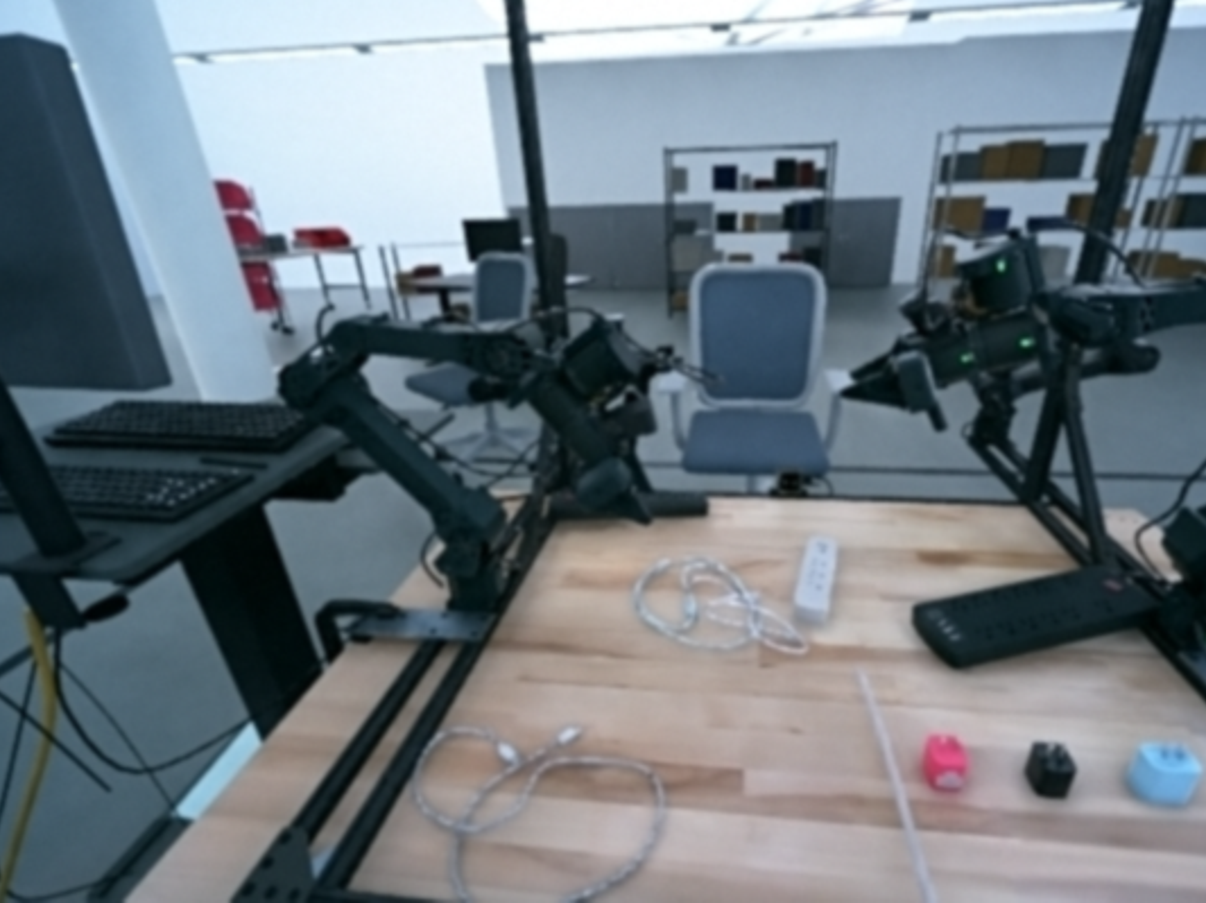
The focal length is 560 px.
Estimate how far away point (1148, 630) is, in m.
0.72
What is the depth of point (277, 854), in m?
0.48
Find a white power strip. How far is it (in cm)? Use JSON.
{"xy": [820, 551], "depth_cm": 86.0}
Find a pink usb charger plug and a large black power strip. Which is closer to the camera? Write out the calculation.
Pink usb charger plug: pixel (937, 761), depth: about 52.7 cm
Large black power strip: pixel (1082, 603), depth: about 71.7 cm
Depths: 52.7 < 71.7
Answer: pink usb charger plug
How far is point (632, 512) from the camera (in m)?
0.66
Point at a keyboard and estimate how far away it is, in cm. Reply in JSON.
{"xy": [191, 494], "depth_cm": 69.2}
